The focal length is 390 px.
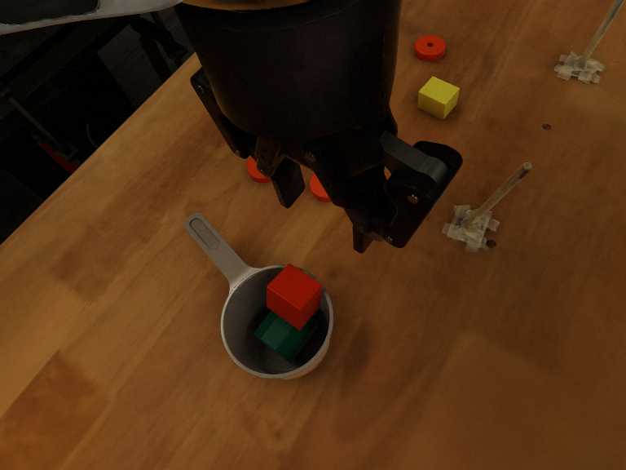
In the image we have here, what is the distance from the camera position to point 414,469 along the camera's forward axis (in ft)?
0.951

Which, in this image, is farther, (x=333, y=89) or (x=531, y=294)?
(x=531, y=294)

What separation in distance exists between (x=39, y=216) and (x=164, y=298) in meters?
0.192

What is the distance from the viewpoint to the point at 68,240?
0.416 meters

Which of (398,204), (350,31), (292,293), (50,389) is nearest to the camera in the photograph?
(350,31)

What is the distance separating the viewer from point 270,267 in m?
0.312

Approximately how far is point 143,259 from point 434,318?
28.9 cm

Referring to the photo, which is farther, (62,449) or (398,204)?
(62,449)

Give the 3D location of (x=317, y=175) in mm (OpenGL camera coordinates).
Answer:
(2, 29, -184)

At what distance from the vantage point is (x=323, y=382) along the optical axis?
0.324 meters

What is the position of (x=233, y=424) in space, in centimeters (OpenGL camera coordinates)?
(-6.5, -15.5, -31.7)

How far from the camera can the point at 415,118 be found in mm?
442

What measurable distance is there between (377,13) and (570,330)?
32.2 centimetres

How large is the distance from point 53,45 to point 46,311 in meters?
0.371

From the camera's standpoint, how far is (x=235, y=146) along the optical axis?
233mm

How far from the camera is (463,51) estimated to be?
48.3 cm

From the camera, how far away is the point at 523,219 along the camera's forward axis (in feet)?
1.222

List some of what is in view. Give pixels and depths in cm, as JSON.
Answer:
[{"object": "yellow toy block", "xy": [433, 98], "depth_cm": 41.7}, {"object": "white post", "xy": [587, 75], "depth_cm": 44.1}, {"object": "orange disc", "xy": [425, 48], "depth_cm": 47.8}, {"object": "red toy cube", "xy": [293, 287], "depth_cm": 28.7}]
